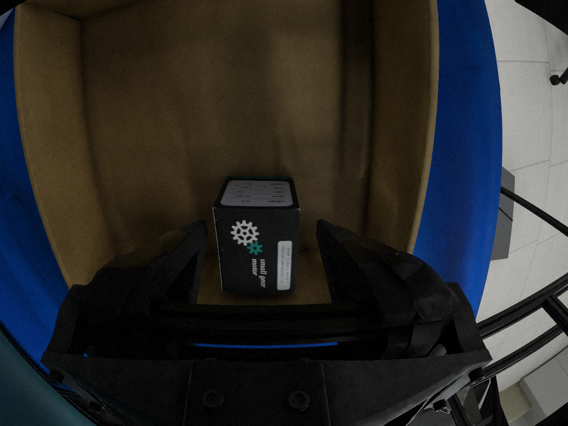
How far ahead of the fingertips, along the gripper's axis, is the surface at [113, 170]? Use a full sentence.
=> Measured along the approach axis, the fingertips are short of the surface at [113, 170] by 45 mm.
left/right distance from the fingertips to the surface at [348, 52]
Use a full sentence.
=> In the left-right direction, the surface at [348, 52] is displaced from the claw by 58 mm to the right.
how far in front of the tool tip is the surface at [380, 233], along the approach
Use a full sentence.
=> In the pointing direction, the distance still to close between the jaws and the surface at [380, 233] is 9 mm.
What's the sideways correction so the jaws line up with the surface at [380, 233]? Use a full sentence.
=> To line the gripper up with the surface at [380, 233], it needs to move 80 mm to the right.
left or right to line up w/ the surface at [113, 170]? Use a full sentence.
=> With the gripper as reference, the surface at [113, 170] sits to the left.
What is the projected distance from the fingertips to the surface at [348, 52] along the approach direction? Use a full sentence.
=> Measured along the approach axis, the fingertips are short of the surface at [348, 52] by 57 mm.
